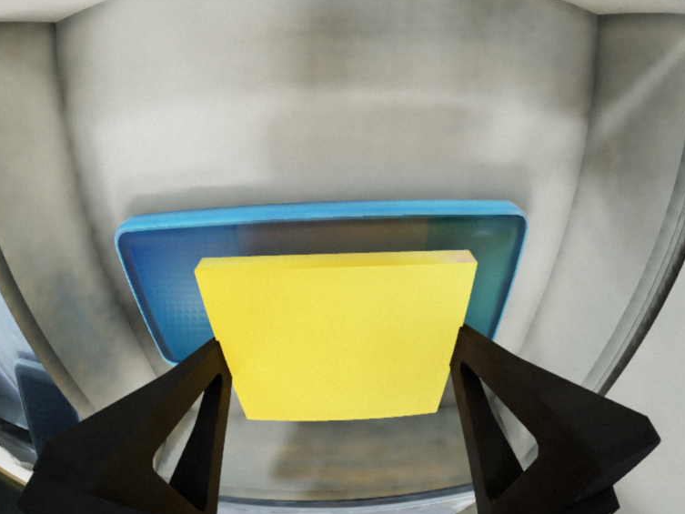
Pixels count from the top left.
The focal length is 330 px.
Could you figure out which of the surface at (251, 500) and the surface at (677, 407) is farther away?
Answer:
the surface at (251, 500)
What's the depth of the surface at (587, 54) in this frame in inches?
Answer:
around 3.6in
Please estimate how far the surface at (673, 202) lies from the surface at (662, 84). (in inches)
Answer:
around 1.6in
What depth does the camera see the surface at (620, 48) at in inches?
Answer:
around 3.0in
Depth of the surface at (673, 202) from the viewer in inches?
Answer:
around 2.8in
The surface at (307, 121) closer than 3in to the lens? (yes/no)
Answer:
no
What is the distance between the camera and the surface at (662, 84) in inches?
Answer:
around 2.4in
